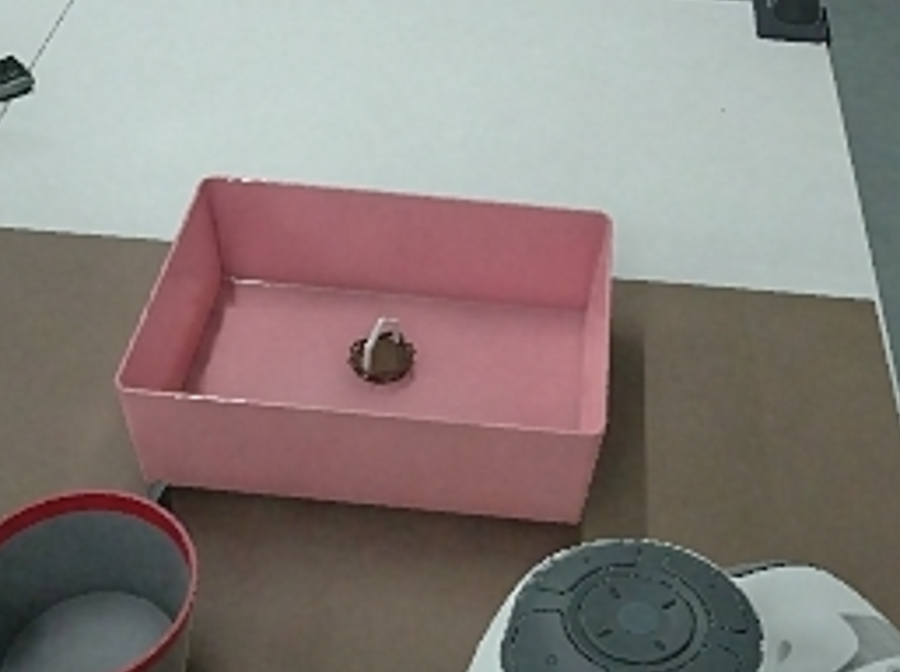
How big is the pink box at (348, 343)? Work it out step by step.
Physical size ≈ 33.1 cm
Opposite edges: (140, 324), (609, 369)
Apparent size = √((609 − 140)² + (369 − 324)²) = 471 px
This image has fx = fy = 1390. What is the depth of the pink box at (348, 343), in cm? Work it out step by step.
Distance from the camera = focal length × physical size ÷ apparent size = 1390 × 33.1 ÷ 471 = 97.7 cm
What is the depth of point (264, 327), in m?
1.082
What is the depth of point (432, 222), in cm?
108.1
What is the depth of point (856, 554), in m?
0.947
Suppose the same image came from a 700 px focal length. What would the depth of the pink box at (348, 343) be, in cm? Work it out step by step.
Distance from the camera = focal length × physical size ÷ apparent size = 700 × 33.1 ÷ 471 = 49.2 cm
